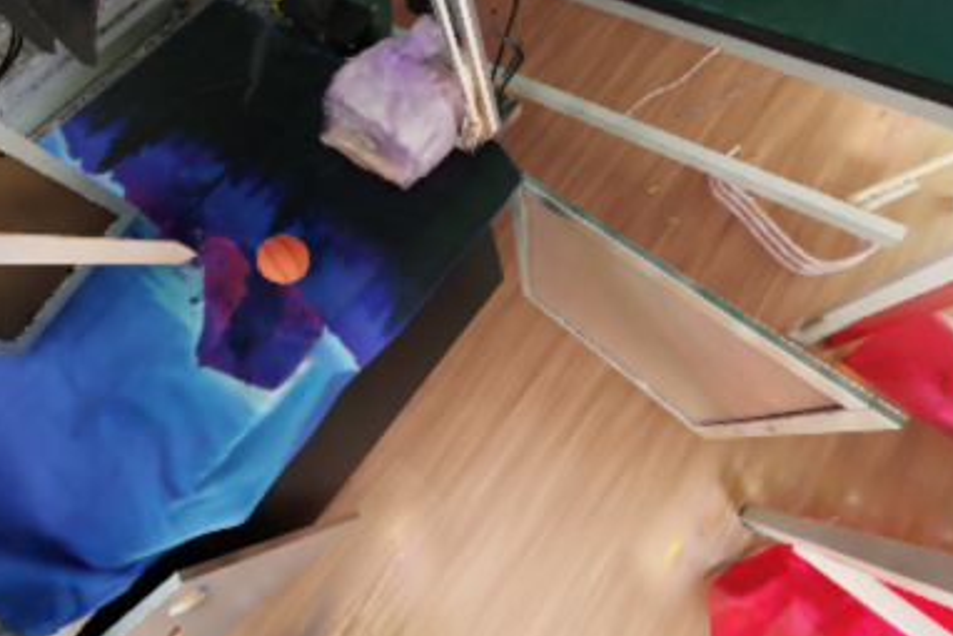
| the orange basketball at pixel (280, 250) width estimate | 59 mm |
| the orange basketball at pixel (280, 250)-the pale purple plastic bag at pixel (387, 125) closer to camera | The orange basketball |
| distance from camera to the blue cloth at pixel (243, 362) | 496 mm |
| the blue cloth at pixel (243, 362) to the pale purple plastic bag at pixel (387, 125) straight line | 365 mm |
